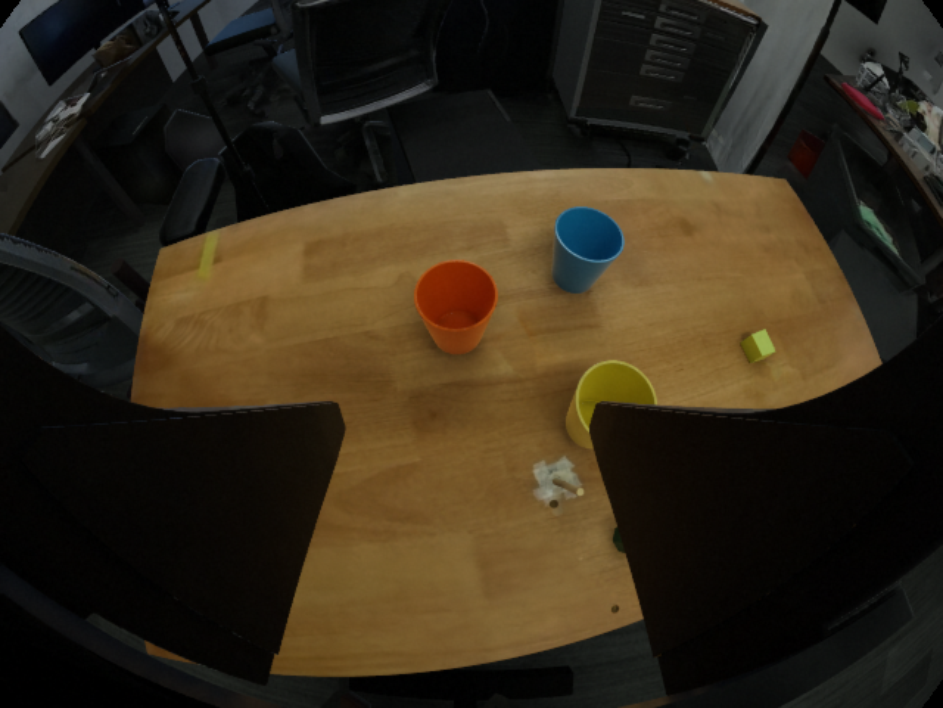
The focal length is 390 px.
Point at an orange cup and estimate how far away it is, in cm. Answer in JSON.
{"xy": [441, 303], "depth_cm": 42.0}
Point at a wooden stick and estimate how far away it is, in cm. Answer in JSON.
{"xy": [550, 477], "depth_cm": 37.1}
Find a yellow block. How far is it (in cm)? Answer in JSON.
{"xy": [762, 344], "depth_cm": 40.9}
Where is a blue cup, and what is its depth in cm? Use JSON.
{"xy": [576, 269], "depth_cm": 39.9}
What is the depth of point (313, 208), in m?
0.509
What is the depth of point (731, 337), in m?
0.442
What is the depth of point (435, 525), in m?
0.357
